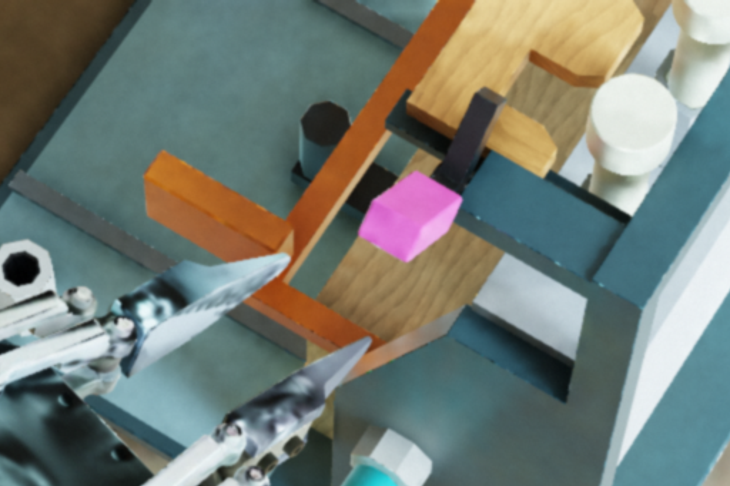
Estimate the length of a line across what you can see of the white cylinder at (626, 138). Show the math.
Real span ≈ 2.5 cm
Edges: (587, 117), (664, 159)
Span in pixels = √((664 − 587)² + (159 − 117)²) = 88 px
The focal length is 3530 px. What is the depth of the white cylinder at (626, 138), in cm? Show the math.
Distance = focal length × real span / span in pixels = 3530 × 2.5 / 88 = 100.3 cm
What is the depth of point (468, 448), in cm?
112.6
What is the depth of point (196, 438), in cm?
128.5
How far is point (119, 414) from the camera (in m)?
1.288
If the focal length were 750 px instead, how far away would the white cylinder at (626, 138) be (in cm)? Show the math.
Distance = focal length × real span / span in pixels = 750 × 2.5 / 88 = 21.3 cm
